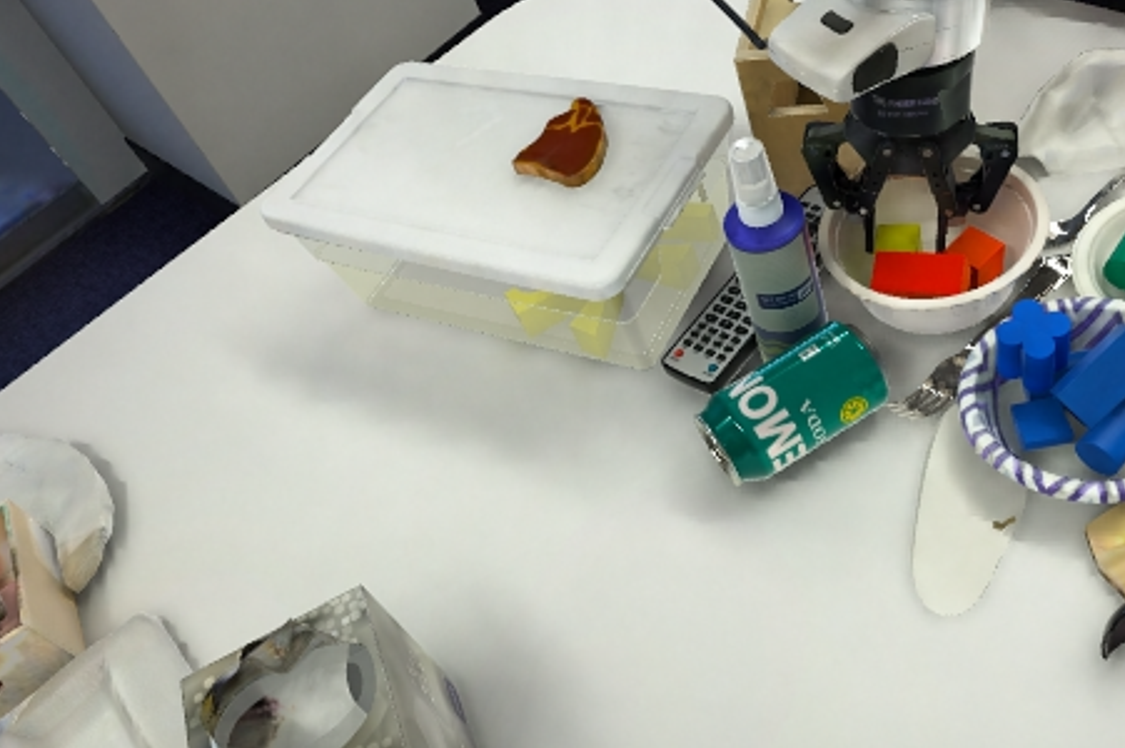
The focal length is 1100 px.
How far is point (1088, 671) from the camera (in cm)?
59.1
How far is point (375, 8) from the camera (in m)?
2.296
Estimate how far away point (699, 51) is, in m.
1.057
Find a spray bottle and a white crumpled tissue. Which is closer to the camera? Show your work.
Spray bottle: pixel (779, 290), depth ~ 69.6 cm
White crumpled tissue: pixel (1106, 125), depth ~ 82.9 cm
Compare the depths: 69.6 < 82.9
Answer: spray bottle
